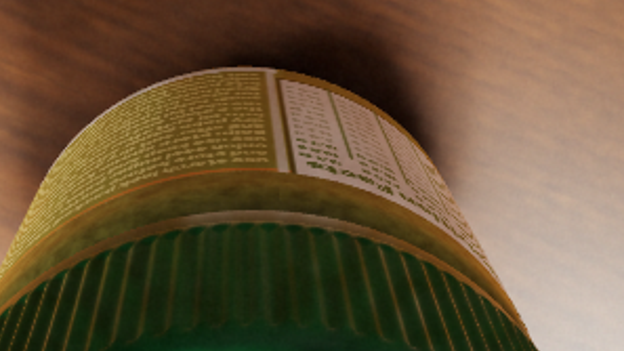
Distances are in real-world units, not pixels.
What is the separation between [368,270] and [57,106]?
8.0 centimetres

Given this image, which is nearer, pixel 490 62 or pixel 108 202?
pixel 108 202

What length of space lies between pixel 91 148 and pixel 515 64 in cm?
6.4

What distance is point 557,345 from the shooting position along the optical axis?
6.69 inches

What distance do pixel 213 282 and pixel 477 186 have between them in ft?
0.286

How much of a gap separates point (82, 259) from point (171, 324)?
1.9cm

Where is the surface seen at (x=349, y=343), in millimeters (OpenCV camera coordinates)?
(3, 12, 73)

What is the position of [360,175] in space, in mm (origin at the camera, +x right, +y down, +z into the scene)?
(5, 0, 108)

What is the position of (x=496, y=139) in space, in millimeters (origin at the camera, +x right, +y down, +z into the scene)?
(28, -5, 158)

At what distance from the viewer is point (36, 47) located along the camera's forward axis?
148mm

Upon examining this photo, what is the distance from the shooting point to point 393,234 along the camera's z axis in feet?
0.322

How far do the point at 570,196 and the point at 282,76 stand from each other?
0.051m

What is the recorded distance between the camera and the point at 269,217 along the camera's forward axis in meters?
0.092

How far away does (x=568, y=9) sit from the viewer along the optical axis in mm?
152

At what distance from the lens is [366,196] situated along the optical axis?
0.103m

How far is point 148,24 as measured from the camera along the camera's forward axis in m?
0.148

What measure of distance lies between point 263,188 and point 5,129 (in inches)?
2.67

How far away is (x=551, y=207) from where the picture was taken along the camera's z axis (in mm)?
162

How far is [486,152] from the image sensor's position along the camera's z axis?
0.519 feet
